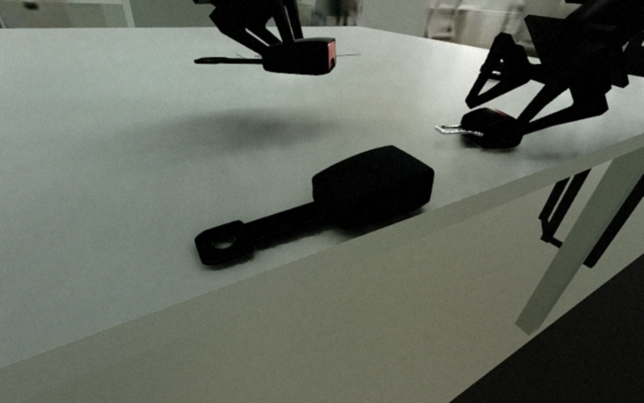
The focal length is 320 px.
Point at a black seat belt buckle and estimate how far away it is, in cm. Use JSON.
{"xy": [340, 194], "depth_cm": 20.1}
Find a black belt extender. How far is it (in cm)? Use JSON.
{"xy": [483, 126], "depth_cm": 32.6}
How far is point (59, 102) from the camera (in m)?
0.400
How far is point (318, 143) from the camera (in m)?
0.327
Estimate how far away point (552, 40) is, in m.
0.303
